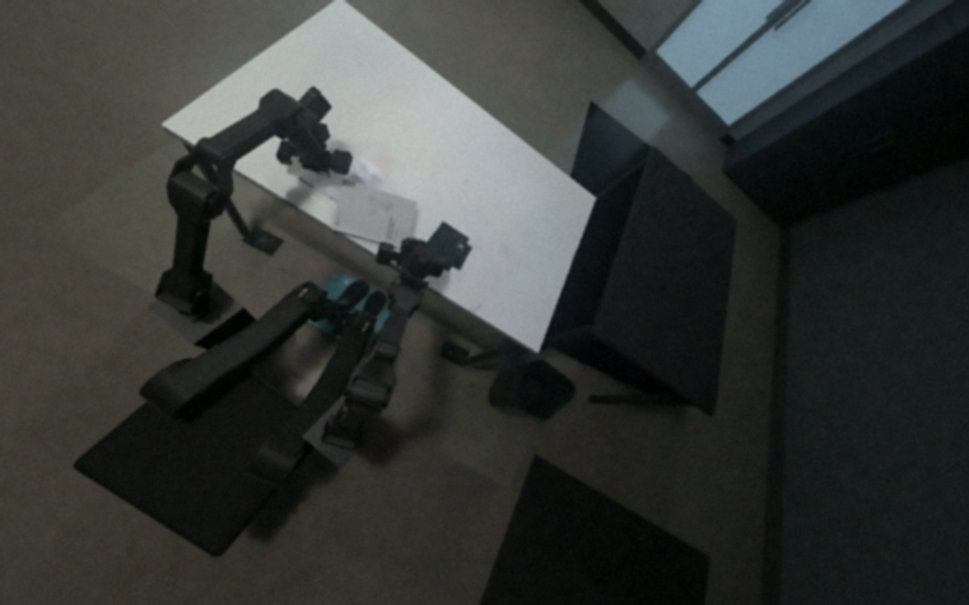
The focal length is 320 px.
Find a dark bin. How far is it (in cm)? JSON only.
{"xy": [515, 383], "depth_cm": 155.2}
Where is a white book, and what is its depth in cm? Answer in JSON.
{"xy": [356, 203], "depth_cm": 93.9}
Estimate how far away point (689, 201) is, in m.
1.73
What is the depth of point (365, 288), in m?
1.59
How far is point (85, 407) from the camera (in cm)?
115.1
